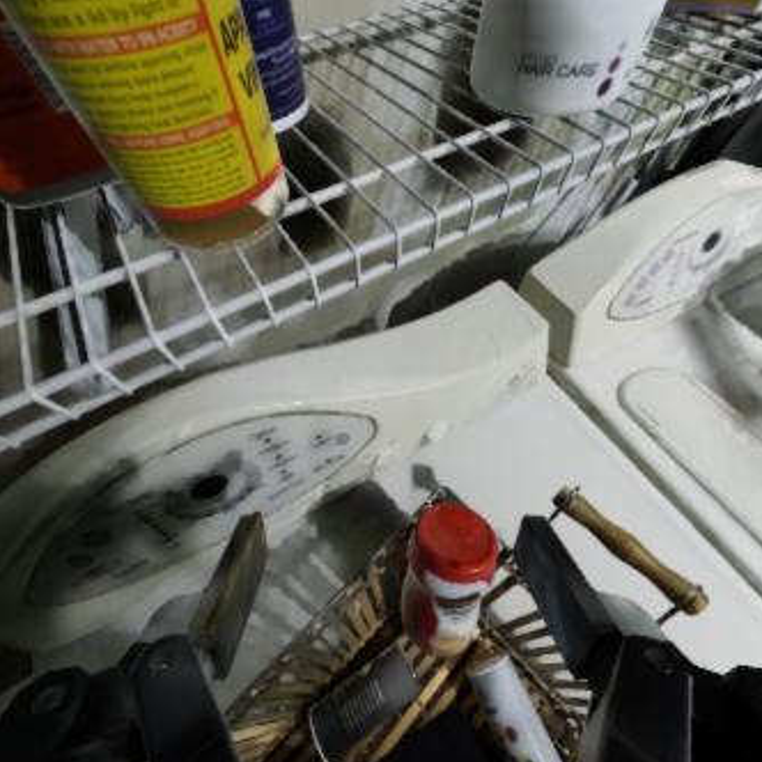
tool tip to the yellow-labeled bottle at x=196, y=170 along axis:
0.055 meters
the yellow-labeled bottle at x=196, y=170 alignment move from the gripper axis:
Left: 0.074 meters, up: 0.114 meters
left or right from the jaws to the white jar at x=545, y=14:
Right
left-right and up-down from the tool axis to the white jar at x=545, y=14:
Right: 0.087 meters, up: 0.198 meters
